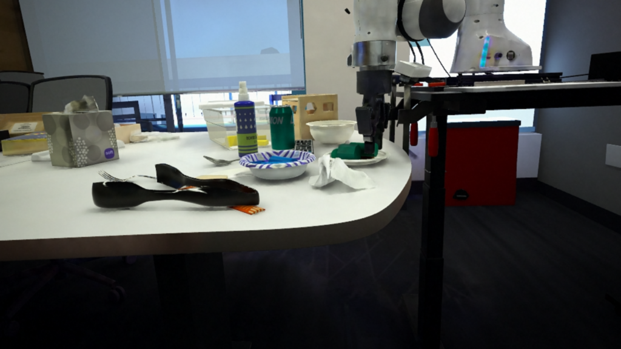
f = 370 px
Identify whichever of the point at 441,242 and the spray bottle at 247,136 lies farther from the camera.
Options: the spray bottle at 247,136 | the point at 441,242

the point at 441,242

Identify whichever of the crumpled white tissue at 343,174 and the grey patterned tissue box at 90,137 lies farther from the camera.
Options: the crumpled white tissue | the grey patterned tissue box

the grey patterned tissue box

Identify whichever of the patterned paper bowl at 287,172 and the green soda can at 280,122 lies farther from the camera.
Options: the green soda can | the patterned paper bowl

the green soda can

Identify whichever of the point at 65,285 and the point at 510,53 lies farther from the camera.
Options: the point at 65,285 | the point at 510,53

the point at 65,285

